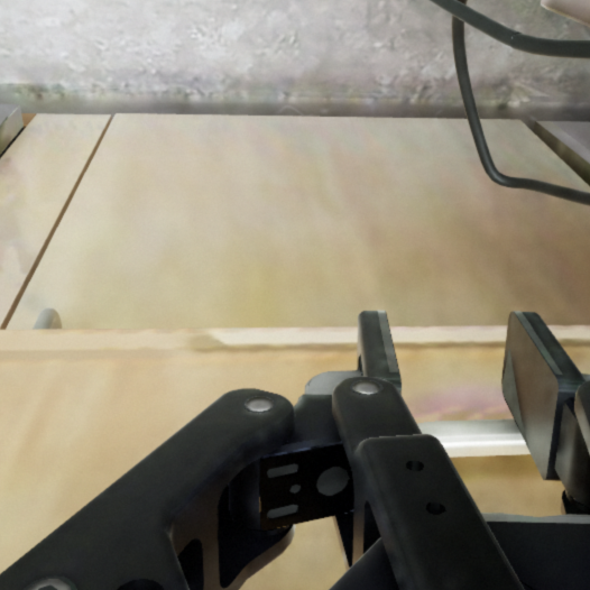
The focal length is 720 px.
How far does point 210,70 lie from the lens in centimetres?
87.1

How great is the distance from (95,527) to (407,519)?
3.9 cm

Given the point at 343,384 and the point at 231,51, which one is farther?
the point at 231,51

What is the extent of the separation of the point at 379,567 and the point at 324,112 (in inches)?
33.84

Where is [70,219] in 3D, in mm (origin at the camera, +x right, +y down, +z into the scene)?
(-173, -58, 557)

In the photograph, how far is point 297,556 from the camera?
175 mm

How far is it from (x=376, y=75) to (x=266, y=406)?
0.825 meters

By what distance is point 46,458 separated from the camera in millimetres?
200

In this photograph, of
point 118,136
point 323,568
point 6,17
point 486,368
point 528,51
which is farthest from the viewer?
point 6,17

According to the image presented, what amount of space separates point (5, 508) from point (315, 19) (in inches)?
30.28

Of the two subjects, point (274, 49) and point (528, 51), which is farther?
point (274, 49)

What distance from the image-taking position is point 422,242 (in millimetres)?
542

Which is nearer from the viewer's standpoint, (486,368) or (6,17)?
(486,368)

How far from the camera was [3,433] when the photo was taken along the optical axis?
0.208 meters

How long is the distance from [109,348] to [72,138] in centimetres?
52.7

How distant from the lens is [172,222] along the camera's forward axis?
55.8cm

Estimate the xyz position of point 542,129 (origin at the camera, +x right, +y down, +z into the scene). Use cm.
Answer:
(27.1, -18.1, 78.5)

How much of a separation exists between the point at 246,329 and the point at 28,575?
0.173 metres

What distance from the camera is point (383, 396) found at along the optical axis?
123 millimetres

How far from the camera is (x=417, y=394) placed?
228mm

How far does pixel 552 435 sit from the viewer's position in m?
0.137

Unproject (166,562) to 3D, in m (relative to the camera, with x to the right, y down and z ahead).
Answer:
(-0.015, 0.032, 0.087)

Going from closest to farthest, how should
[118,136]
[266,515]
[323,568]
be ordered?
1. [266,515]
2. [323,568]
3. [118,136]
